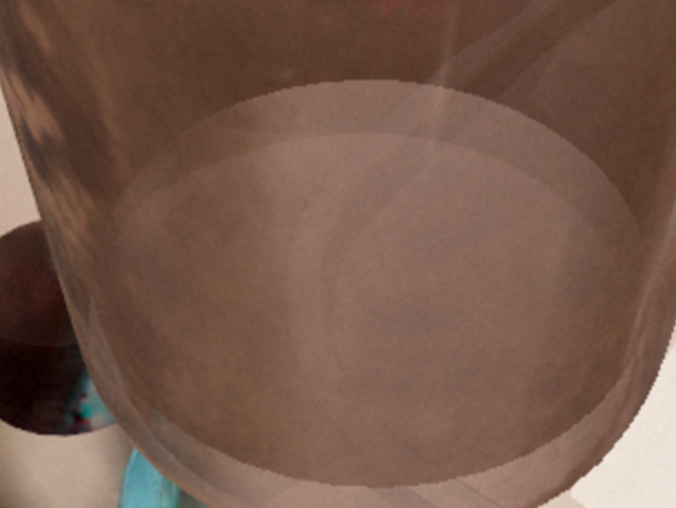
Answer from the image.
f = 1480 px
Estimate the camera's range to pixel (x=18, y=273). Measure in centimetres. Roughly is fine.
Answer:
26
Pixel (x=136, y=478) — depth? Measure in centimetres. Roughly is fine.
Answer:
25
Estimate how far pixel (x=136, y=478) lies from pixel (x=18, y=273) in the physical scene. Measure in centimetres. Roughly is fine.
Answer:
4
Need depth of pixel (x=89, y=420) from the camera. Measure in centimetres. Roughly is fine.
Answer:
26
